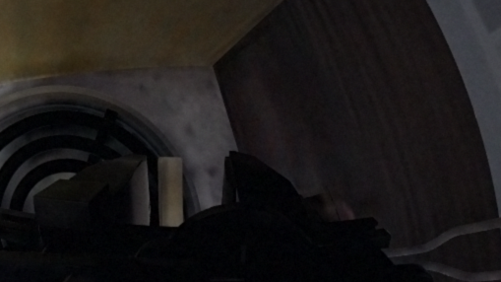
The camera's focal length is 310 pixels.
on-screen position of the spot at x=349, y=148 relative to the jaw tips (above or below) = Above.
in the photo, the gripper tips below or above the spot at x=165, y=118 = Below.
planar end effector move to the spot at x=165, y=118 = 0.7 inches to the left, 0.5 inches up.
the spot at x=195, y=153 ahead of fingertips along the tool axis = 2.8 inches.
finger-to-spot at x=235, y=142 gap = 3.6 inches.
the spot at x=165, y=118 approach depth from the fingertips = 2.8 inches.
